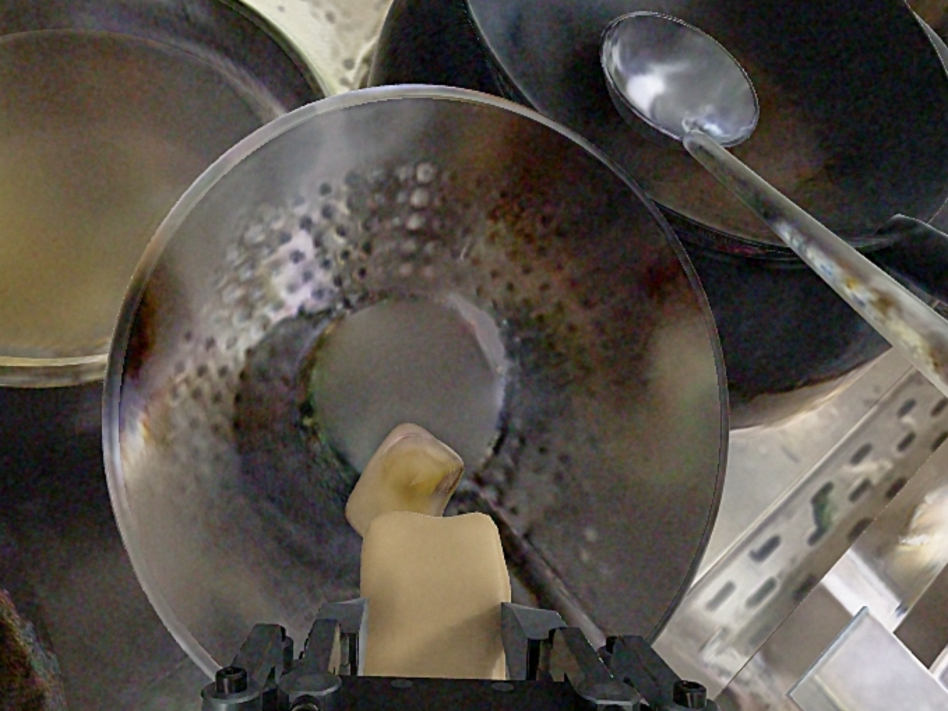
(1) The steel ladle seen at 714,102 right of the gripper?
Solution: Yep
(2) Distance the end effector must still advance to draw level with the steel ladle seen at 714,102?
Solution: Approximately 27.6 cm
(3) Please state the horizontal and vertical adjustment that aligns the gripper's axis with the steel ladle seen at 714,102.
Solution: 20.8 cm right; 28.5 cm up
